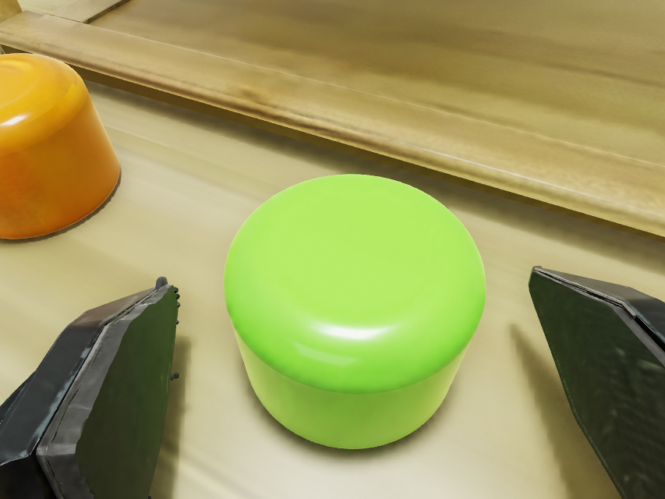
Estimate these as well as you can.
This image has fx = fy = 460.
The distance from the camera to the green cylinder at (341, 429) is 90 mm.
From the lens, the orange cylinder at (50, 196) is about 132 mm away.
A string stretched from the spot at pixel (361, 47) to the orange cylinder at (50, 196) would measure 127 mm.
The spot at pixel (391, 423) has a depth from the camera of 90 mm.
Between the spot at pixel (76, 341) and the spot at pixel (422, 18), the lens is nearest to the spot at pixel (76, 341).
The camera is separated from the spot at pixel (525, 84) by 165 mm.
